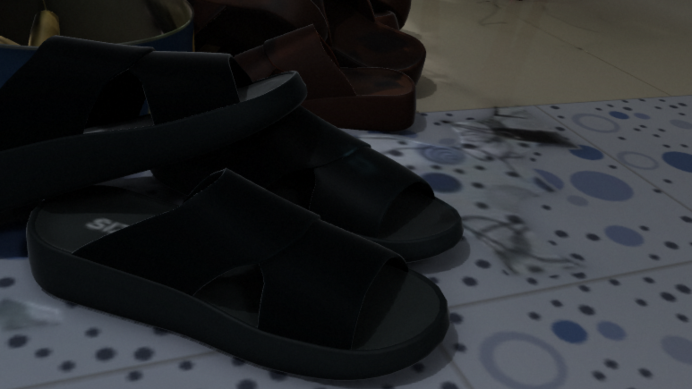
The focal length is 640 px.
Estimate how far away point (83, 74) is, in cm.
38.2
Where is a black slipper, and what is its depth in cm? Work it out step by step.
Pixel: (25, 132)
Endpoints: (64, 36), (105, 181)
Size in pixels = sqrt((105 - 64)**2 + (181 - 36)**2) = 151 px
True size ~ 9.0 cm
Depth = focal length * true size / size in pixels = 640 * 9.0 / 151 = 38.1 cm
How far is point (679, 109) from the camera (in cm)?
77.1
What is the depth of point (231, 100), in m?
0.395
